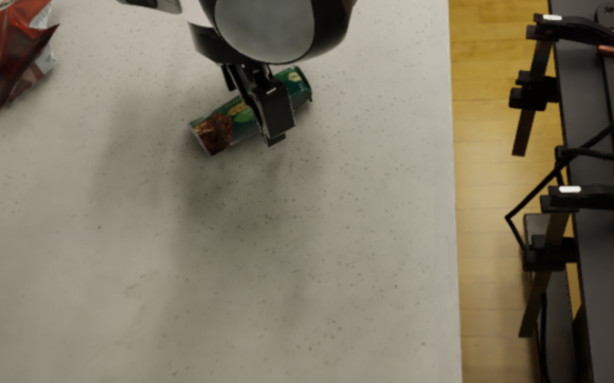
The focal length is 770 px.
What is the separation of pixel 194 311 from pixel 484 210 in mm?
1082

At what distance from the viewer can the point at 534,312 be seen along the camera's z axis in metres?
0.875

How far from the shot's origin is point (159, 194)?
77.1 centimetres

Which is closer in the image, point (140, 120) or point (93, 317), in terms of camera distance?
point (93, 317)

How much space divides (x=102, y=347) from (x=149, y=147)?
21.4cm

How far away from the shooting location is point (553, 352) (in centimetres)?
141.0

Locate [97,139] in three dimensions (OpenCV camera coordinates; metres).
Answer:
(-0.221, -0.055, 0.816)

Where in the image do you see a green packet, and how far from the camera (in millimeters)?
(227, 129), 772 millimeters

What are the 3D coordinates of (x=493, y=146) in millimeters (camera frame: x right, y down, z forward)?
(424, -102, 1741)

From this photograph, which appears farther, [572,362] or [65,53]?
[572,362]

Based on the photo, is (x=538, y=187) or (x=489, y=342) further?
(x=489, y=342)

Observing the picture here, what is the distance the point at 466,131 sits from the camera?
5.808 feet

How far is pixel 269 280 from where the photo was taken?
707 millimetres

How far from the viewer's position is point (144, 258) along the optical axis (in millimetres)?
737

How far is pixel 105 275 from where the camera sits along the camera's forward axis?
28.91 inches

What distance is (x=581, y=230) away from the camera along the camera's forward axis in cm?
69.5

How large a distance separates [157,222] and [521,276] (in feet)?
3.359

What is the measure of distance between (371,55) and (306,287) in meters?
0.270
